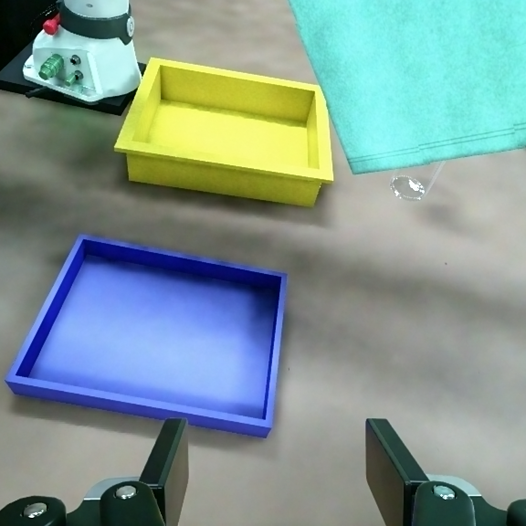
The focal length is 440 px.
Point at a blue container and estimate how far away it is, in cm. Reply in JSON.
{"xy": [196, 326], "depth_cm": 60.8}
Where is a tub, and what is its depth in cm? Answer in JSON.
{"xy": [266, 141], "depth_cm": 88.7}
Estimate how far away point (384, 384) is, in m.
0.60
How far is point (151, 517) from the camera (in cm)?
9.1
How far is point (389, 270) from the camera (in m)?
0.73
